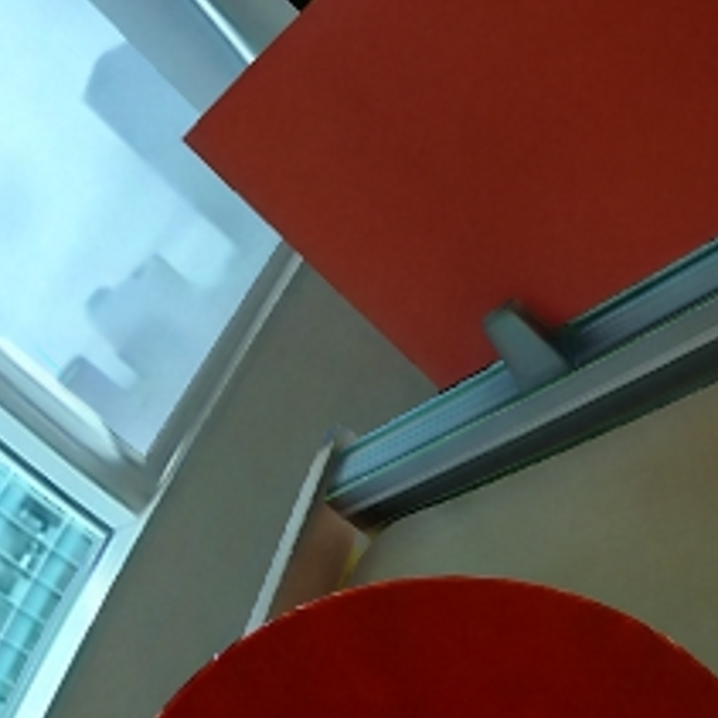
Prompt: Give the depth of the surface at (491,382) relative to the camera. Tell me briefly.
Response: Approximately 68.1 cm.

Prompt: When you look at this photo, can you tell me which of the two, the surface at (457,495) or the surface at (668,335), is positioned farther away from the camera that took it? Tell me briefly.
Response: It would be the surface at (457,495).

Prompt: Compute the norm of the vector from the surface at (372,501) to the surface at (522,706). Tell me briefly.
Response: Roughly 65.6 cm in a straight line.

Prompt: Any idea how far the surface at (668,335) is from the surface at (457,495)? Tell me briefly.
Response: About 26.3 cm.

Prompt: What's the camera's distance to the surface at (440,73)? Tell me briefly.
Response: Its depth is about 49.6 cm.

